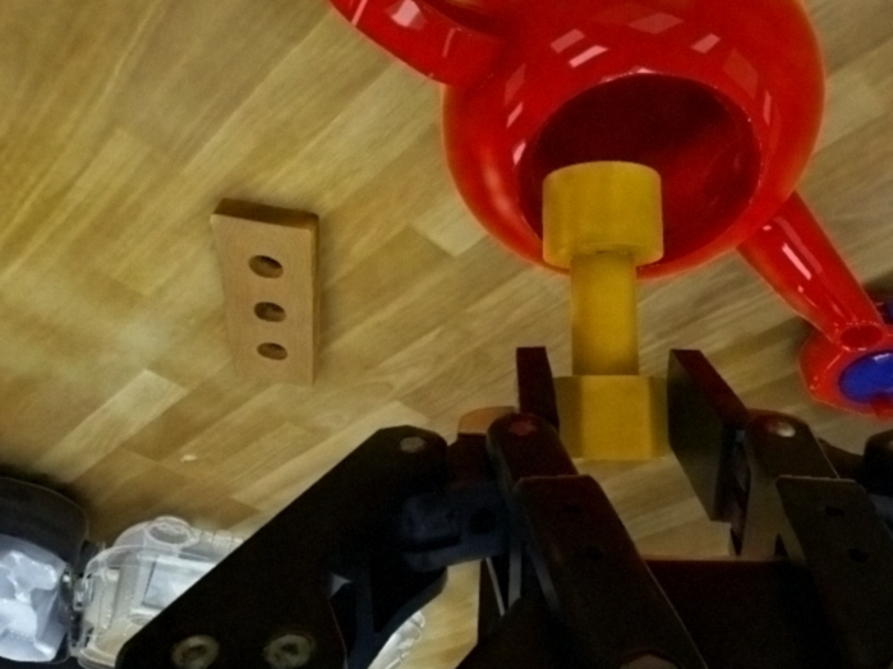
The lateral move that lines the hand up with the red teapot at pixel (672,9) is 11 millimeters right.
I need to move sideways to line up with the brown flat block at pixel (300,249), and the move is 105 millimeters left.
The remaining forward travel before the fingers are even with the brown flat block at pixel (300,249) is 136 millimeters.
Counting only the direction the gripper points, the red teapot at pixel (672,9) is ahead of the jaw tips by 7 millimeters.
